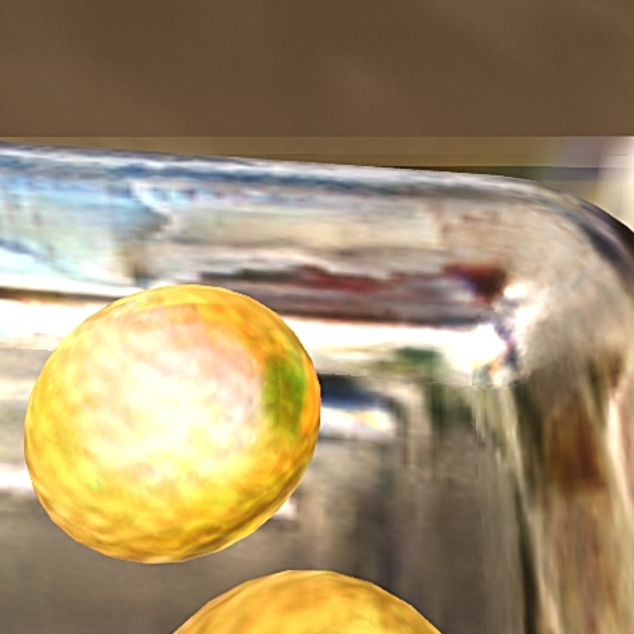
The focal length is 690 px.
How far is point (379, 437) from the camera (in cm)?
16.5
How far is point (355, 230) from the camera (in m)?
0.16
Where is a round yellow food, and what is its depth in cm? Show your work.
Pixel: (168, 379)
Edge pixels: (23, 423), (320, 423)
Apparent size = 320 − 23 = 297 px
Actual size ≈ 5.5 cm
Distance from the camera = focal length × actual size / apparent size = 690 × 5.5 / 297 = 12.8 cm
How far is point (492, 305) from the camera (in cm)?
16.5
